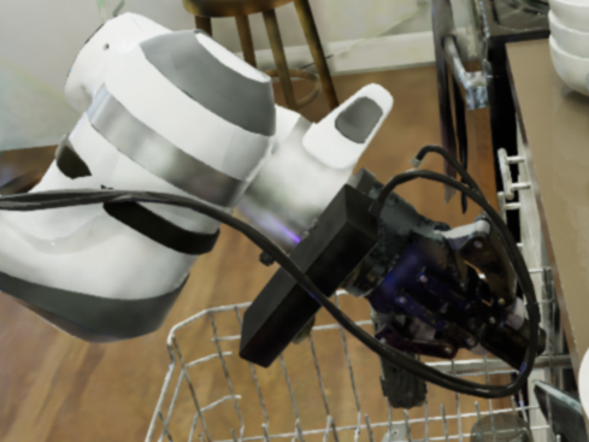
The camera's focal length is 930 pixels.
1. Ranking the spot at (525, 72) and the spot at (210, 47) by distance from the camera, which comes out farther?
The spot at (525, 72).
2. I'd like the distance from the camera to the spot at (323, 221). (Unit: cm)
Roughly 54.6 centimetres.
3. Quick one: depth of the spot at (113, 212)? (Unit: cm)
Roughly 49.7 centimetres.
